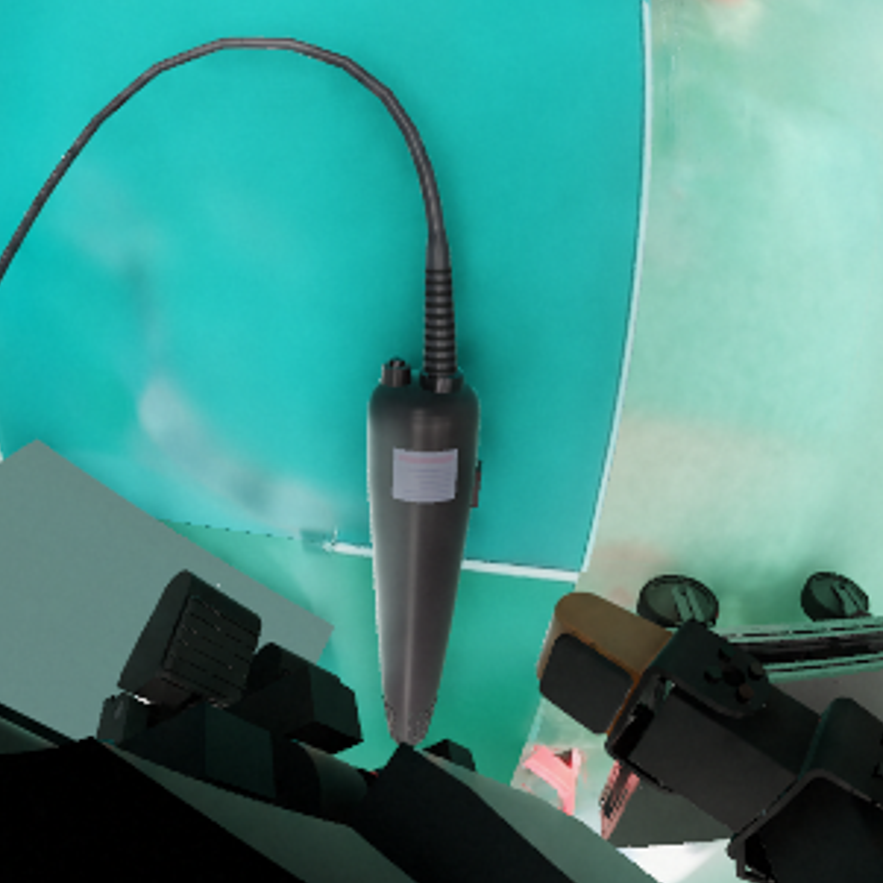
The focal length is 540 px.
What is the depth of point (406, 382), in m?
0.162
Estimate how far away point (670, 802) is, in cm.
77.5
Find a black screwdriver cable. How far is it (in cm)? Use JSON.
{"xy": [438, 265], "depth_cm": 14.1}
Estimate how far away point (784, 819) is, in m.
0.079
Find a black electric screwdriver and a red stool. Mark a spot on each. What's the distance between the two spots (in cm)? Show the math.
Black electric screwdriver: at (412, 617), depth ≈ 19.3 cm
Red stool: at (564, 778), depth ≈ 119.8 cm
Gap across the image ≈ 85.1 cm
Depth gap = 119.8 - 19.3 = 100.5 cm
Straight-line distance = sqrt(gap across the image^2 + depth gap^2) = sqrt(85.1^2 + 100.5^2) = 131.7 cm
